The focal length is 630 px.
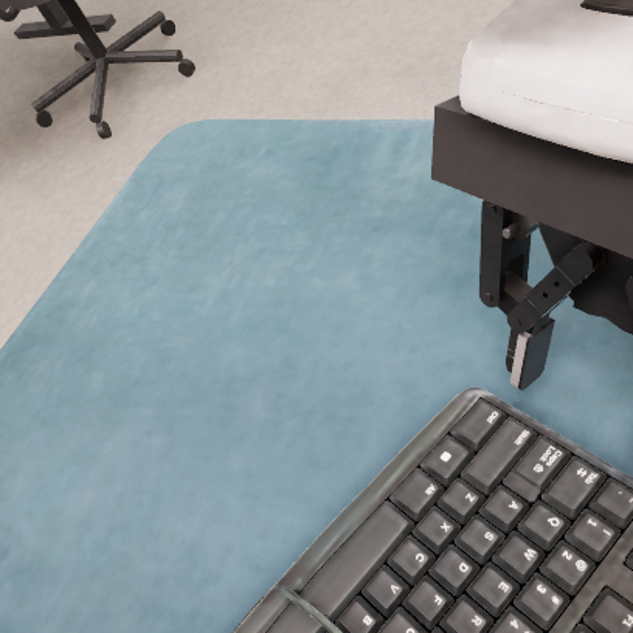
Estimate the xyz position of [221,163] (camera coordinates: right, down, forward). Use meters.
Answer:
(-0.086, -0.137, 0.579)

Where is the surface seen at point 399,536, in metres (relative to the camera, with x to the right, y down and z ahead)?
(0.041, 0.109, 0.304)

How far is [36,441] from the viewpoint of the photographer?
450mm

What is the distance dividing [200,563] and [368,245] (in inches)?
9.52

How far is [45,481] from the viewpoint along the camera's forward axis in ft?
1.394

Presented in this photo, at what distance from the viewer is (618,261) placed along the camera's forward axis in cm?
25.2

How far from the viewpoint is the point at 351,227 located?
0.473 metres

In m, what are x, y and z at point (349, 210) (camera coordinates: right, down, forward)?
(0.026, -0.081, 0.485)

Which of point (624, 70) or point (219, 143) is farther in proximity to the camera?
point (219, 143)

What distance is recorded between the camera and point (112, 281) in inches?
20.87

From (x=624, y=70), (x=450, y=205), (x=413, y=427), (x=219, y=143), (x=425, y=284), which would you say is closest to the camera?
(x=624, y=70)

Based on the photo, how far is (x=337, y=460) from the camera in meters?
0.362

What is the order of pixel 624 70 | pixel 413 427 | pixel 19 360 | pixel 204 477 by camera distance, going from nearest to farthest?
pixel 624 70 → pixel 413 427 → pixel 204 477 → pixel 19 360

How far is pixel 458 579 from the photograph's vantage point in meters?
0.281

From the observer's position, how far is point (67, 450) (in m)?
0.435

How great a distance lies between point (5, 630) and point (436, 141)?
36.8cm

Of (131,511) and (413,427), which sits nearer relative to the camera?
(413,427)

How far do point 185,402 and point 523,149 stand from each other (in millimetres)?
303

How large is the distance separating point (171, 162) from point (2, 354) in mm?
232

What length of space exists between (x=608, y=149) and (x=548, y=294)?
0.131 metres

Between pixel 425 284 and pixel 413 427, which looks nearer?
pixel 413 427

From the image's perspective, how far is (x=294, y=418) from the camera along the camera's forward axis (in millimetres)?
389

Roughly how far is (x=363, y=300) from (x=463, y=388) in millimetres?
99
